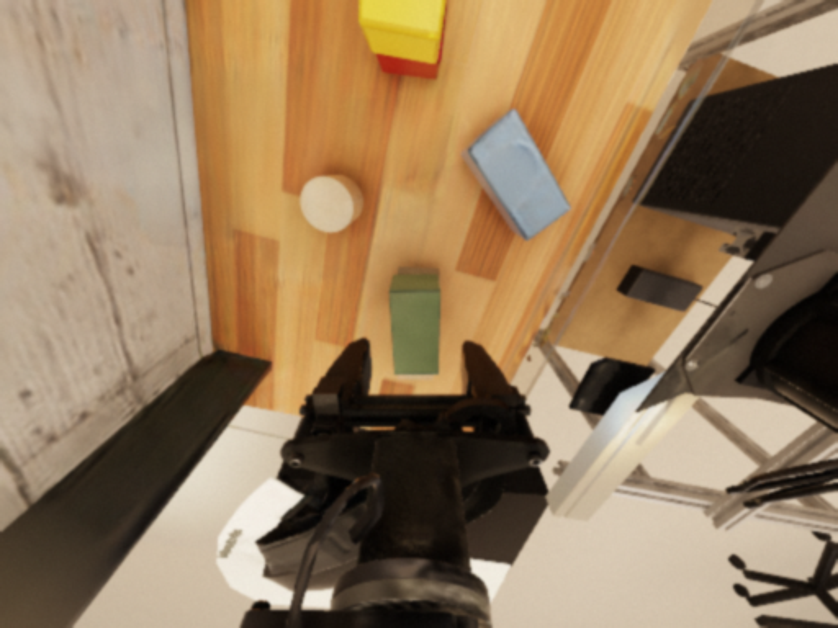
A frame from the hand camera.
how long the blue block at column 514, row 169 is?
Around 5.9 cm.
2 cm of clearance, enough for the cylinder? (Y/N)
N.
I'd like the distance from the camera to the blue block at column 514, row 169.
Around 14.5 cm.
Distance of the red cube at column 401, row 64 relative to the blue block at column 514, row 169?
Around 7.3 cm.
